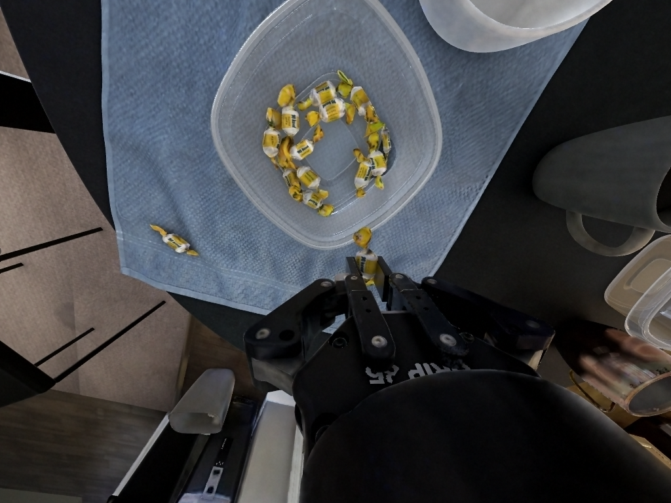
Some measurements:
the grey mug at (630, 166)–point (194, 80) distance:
382 millimetres
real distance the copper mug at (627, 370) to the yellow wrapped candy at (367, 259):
388 millimetres
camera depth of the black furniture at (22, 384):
657 millimetres
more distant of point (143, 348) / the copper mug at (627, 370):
point (143, 348)
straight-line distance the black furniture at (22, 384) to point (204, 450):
906 millimetres
